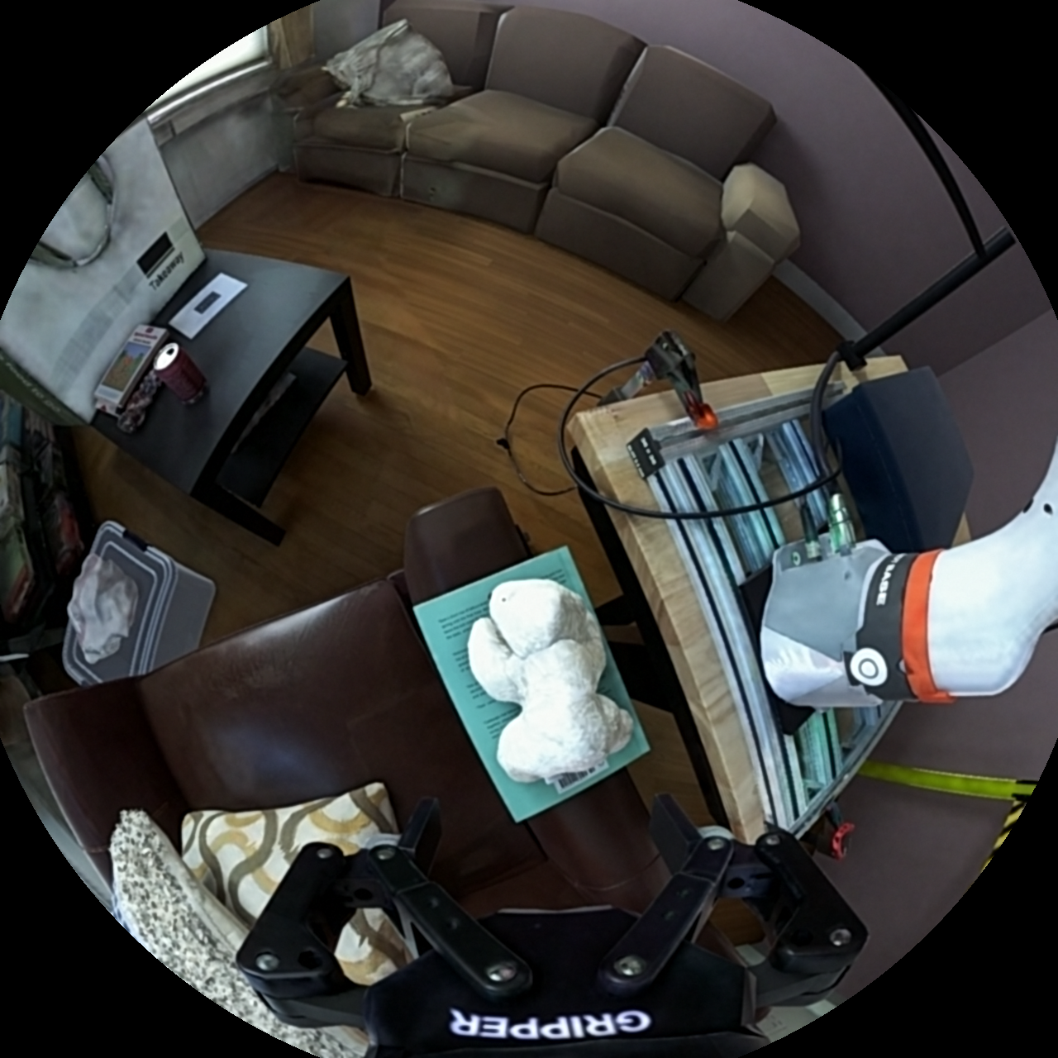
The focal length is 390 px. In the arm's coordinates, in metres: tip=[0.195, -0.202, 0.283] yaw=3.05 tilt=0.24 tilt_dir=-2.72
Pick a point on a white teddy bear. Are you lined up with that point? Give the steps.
White teddy bear: at (531, 655)
Spot straight below the gripper: (490, 708)
Gap right in the image ≈ 0.020 m
Gap up in the image ≈ 0.058 m
Image right, in the arm's axes = (cos(yaw), sin(yaw)) = (cos(3.05), sin(3.05)) = (-0.996, 0.091)
Image up, in the arm's axes = (-sin(yaw), cos(yaw)) = (-0.091, -0.996)
Move = gap right × image right + gap up × image up = 0.020 × (-0.996, 0.091) + 0.058 × (-0.091, -0.996) = (-0.025, -0.056) m
Goal = tip + move = (0.195, -0.202) + (-0.025, -0.056) = (0.170, -0.258) m
Distance to move = √((-0.025)² + (-0.056)²) = 0.061 m
Lined up (within 0.02 m)? 0.061 ≥ 0.02, so no
